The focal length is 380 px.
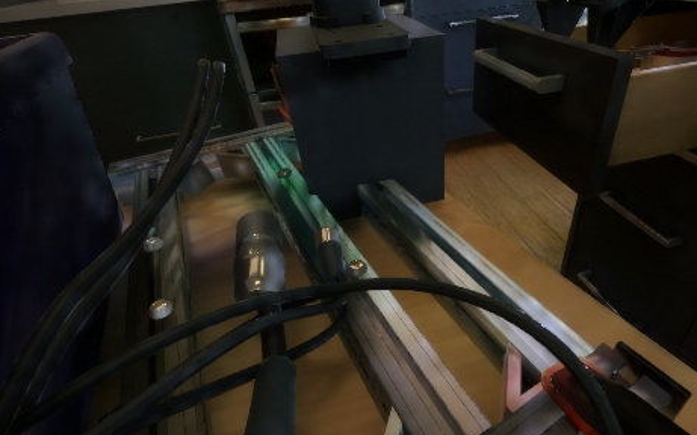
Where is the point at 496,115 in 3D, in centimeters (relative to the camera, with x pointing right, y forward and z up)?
(23.5, 57.3, 16.1)

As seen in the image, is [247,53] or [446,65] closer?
[247,53]

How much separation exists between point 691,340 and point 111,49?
76.13 inches

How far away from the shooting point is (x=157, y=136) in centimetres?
169.4

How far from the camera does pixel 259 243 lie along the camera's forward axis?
233 mm

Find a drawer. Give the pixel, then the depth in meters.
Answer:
(672, 249), 0.611 meters

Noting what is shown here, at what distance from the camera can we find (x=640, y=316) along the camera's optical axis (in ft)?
2.36

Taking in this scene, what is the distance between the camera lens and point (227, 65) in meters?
1.62

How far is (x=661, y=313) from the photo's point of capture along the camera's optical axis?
0.66 metres

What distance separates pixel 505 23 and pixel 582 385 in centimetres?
52.5

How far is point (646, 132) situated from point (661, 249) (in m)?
0.37

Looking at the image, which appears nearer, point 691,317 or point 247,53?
point 691,317

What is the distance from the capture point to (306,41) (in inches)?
13.69

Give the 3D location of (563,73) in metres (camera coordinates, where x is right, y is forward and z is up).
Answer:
(0.240, 0.397, 0.162)

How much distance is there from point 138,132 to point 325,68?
1.65m

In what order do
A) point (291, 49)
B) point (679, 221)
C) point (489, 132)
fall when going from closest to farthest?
1. point (291, 49)
2. point (679, 221)
3. point (489, 132)

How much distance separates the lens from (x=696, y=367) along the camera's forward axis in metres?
0.60

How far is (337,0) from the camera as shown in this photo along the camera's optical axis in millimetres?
326
